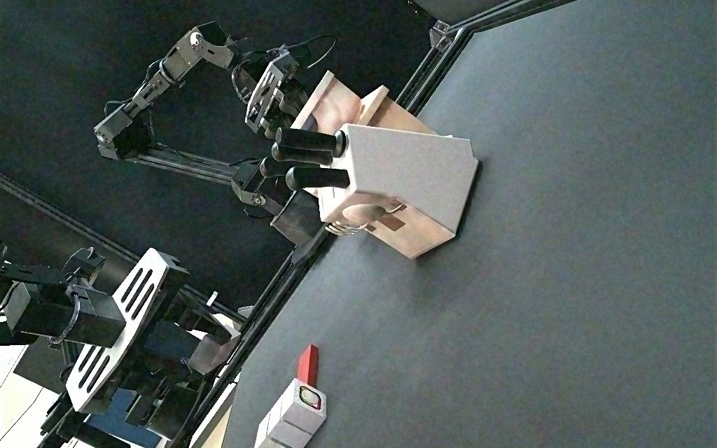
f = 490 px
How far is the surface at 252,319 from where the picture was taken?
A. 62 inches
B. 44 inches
B
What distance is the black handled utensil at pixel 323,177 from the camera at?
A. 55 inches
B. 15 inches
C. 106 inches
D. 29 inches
B
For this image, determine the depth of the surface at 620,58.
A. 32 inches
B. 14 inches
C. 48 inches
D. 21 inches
B
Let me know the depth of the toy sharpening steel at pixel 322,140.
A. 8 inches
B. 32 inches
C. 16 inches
C
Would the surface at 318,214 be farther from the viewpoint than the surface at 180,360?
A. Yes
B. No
A
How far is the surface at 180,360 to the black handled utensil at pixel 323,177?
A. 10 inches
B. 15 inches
A
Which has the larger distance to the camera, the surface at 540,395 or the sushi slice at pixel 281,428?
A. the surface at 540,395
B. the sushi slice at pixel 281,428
B
